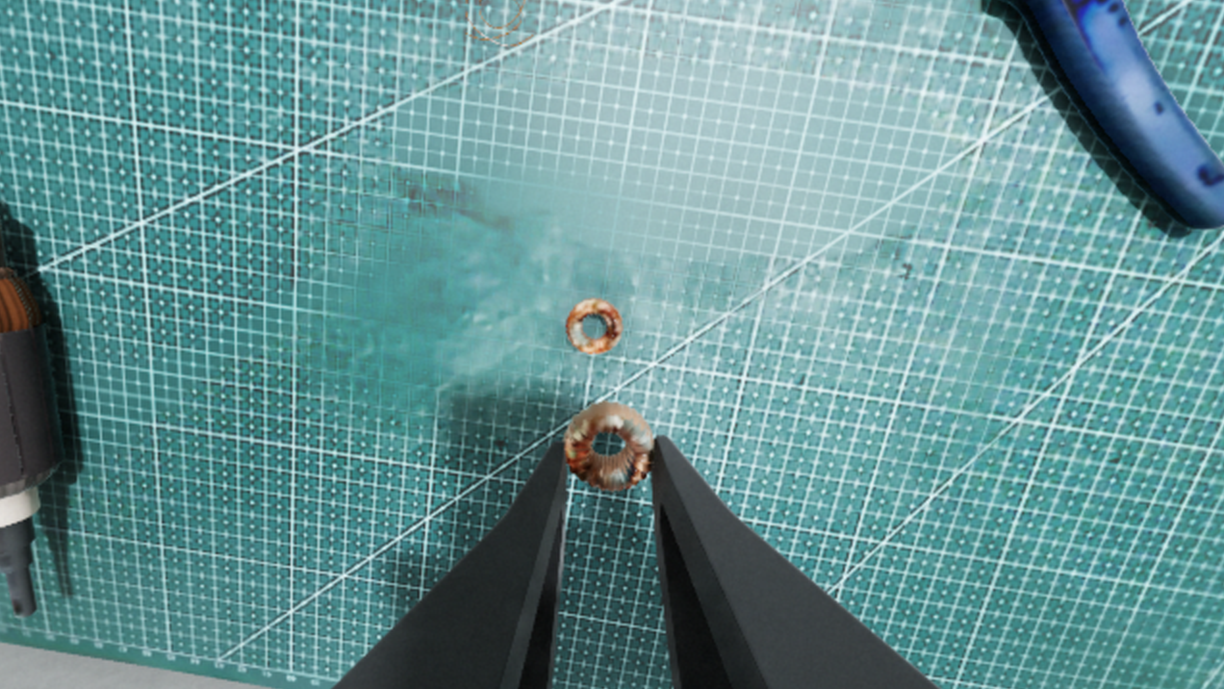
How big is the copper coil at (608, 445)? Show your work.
True size ≈ 2.0 cm
Endpoints: (608, 402), (608, 490)
Apparent size = 490 - 402 = 88 px
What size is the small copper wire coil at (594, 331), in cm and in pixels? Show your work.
True size ≈ 1.8 cm
Endpoints: (594, 296), (594, 354)
Apparent size = 354 - 296 = 58 px
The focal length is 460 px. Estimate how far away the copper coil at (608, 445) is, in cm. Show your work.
Distance = focal length · true size / apparent size = 460 · 2.0 / 88 = 10.5 cm
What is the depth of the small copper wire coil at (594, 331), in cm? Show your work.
Distance = focal length · true size / apparent size = 460 · 1.8 / 58 = 14.3 cm
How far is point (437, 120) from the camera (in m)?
0.134
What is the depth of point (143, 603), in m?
0.179
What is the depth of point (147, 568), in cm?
17.5
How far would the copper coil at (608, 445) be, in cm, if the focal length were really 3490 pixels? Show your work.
Distance = focal length · true size / apparent size = 3490 · 2.0 / 88 = 79.3 cm
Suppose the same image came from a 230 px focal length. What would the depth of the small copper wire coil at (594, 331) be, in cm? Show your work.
Distance = focal length · true size / apparent size = 230 · 1.8 / 58 = 7.1 cm
